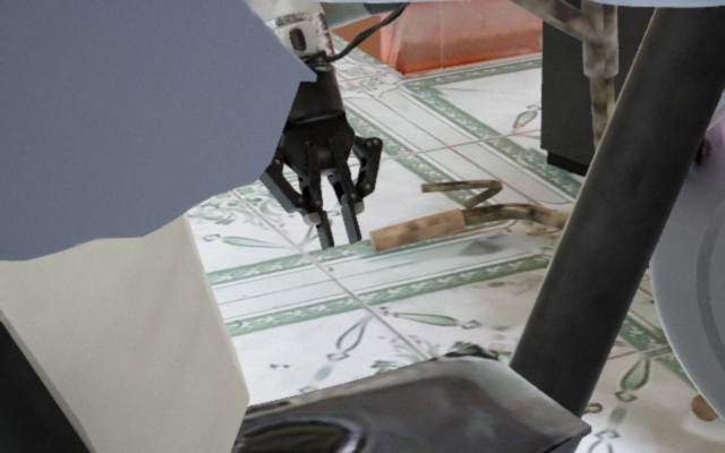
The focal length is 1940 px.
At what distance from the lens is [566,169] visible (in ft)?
7.757

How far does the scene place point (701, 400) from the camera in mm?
1756

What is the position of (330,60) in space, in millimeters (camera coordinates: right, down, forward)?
(-32, -162, 1897)

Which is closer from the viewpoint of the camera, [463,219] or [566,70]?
[463,219]

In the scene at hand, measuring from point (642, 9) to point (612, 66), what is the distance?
1.123 feet

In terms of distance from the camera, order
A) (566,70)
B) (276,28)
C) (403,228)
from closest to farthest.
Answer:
(276,28), (403,228), (566,70)

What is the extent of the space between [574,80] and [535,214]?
9.37 inches

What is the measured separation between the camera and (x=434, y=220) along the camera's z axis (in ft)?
7.011

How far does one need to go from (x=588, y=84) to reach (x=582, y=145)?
0.079m

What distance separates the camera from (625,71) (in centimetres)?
227.0

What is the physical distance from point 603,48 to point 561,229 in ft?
0.861

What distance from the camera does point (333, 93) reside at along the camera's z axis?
1.925 meters

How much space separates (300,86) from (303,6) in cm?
8.1

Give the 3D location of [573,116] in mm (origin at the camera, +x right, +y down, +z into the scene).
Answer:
(252, -132, 2322)

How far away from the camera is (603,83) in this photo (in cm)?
195.0

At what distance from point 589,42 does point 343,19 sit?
0.860ft

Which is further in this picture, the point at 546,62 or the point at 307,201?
the point at 546,62

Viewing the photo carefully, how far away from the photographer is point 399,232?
2.129 meters

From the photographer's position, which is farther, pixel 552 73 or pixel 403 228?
pixel 552 73

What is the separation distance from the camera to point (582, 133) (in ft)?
7.603

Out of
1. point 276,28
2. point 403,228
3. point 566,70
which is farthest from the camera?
point 566,70

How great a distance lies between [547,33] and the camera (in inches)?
91.32

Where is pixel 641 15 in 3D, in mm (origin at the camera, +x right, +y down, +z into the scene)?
(325, -246, 2259)
